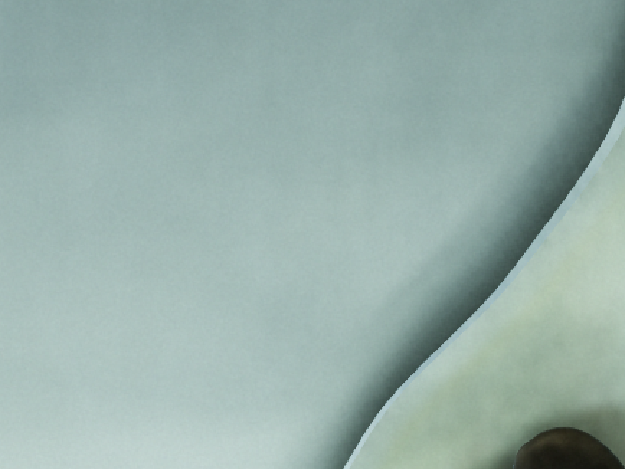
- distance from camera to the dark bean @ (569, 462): 12.2 cm
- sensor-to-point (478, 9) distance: 12.6 cm
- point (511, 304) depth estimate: 12.1 cm
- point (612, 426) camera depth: 12.6 cm
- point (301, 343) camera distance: 13.1 cm
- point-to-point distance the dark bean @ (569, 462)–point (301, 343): 2.2 cm
